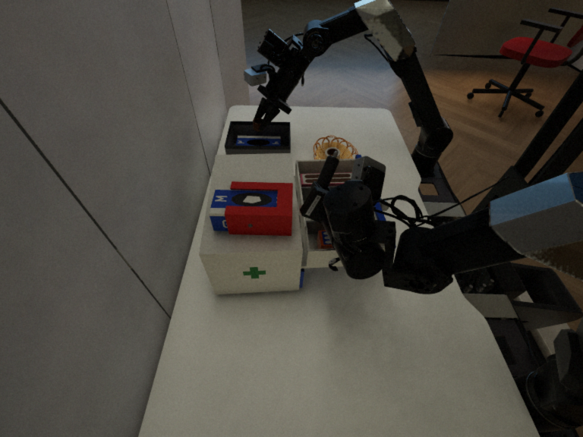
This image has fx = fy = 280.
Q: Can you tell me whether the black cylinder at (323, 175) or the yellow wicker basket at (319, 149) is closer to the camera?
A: black cylinder
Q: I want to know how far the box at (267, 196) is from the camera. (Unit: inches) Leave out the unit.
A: 18.4
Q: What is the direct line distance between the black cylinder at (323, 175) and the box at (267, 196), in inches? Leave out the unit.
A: 4.5
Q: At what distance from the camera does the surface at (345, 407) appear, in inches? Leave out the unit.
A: 17.4
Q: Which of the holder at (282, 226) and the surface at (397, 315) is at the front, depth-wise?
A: holder at (282, 226)
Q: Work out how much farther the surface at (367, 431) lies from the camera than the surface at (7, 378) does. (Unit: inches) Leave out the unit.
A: 8.0
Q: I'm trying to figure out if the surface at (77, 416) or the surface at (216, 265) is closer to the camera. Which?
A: surface at (77, 416)
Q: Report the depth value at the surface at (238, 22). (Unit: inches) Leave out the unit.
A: 44.2
